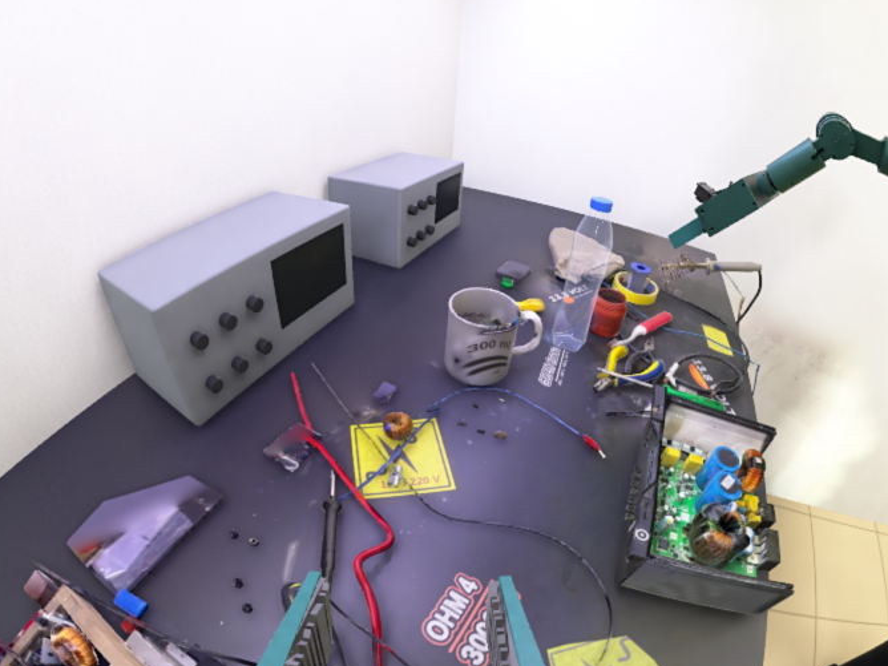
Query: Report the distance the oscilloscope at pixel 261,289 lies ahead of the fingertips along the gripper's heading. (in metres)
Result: Looks like 0.337m.
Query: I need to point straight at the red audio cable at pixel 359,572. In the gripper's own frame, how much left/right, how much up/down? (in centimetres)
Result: The gripper should go 4.7cm left and 10.3cm down.
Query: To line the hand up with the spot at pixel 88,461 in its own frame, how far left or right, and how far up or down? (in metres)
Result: Shift 0.383m left and 0.080m down.
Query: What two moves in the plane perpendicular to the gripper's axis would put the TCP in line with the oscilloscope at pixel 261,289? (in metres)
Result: Move 0.188m left and 0.111m up.
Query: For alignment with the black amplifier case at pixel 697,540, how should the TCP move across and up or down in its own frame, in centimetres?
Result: Move 24.2cm right and 11.0cm down.
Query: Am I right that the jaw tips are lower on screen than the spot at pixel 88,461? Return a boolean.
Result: True.
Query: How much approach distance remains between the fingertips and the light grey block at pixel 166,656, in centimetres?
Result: The light grey block at pixel 166,656 is 7.7cm ahead.
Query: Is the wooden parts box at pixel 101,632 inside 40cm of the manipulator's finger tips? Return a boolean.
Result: true
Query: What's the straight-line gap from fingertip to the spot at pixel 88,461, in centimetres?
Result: Roughly 45.0cm.
